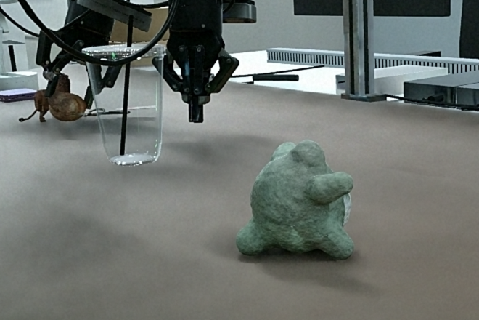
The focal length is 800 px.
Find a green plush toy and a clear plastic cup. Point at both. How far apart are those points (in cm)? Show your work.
Green plush toy: at (286, 205), depth ~ 61.3 cm
Clear plastic cup: at (141, 100), depth ~ 96.5 cm
Difference in the image plane ~ 22.3 cm
Depth difference = 96.5 - 61.3 = 35.2 cm
Distance = sqrt(difference in the image plane**2 + depth difference**2) = sqrt(22.3**2 + 35.2**2) = 41.7 cm
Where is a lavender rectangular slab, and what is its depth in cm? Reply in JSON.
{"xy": [6, 97], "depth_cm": 160.7}
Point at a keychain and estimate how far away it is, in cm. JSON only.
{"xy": [75, 110], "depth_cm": 126.2}
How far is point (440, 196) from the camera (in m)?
0.807
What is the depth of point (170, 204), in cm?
81.5
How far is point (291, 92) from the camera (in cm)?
157.5
